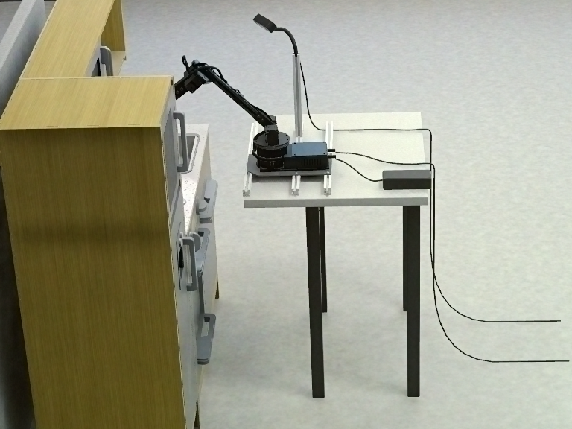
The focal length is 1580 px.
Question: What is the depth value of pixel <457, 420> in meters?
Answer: 4.37

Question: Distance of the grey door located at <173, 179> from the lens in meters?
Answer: 3.86

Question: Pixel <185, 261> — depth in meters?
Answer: 4.08

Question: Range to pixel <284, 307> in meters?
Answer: 4.93

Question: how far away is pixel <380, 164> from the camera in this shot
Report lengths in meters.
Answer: 4.32

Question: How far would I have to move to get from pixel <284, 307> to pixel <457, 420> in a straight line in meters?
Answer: 0.79

